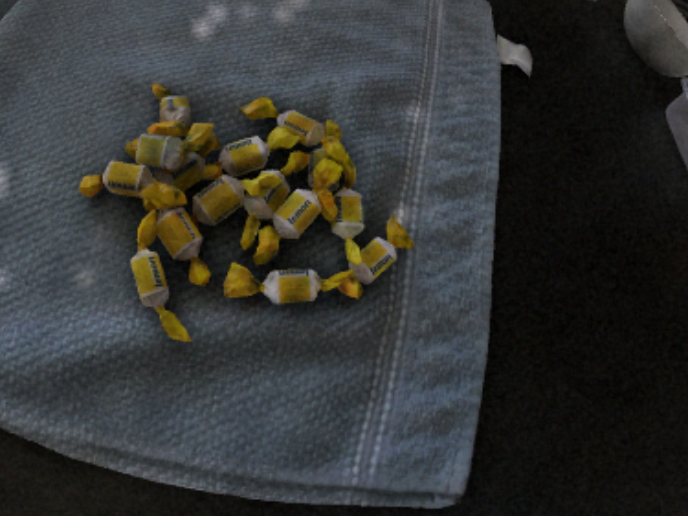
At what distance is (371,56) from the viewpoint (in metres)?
0.268

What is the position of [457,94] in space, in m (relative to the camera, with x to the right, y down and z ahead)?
(0.080, -0.116, 0.285)

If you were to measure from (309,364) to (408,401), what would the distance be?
0.179 feet

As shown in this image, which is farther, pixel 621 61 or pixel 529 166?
pixel 621 61

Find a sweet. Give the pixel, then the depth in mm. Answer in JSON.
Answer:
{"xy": [177, 107], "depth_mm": 185}

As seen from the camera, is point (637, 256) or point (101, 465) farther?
point (637, 256)

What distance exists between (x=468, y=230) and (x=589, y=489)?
206mm

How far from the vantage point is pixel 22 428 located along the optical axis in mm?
138

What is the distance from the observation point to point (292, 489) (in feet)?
0.581

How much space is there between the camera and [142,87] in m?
0.203

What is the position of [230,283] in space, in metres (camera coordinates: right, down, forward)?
(-0.049, 0.011, 0.182)

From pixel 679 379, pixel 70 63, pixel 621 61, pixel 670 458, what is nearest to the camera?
pixel 70 63

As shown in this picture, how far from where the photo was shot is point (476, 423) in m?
0.215

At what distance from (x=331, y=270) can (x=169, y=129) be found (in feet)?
0.333

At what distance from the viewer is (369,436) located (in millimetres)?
197

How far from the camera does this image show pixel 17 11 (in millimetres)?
180

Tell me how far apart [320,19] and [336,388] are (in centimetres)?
23.1

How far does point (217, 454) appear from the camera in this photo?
170mm
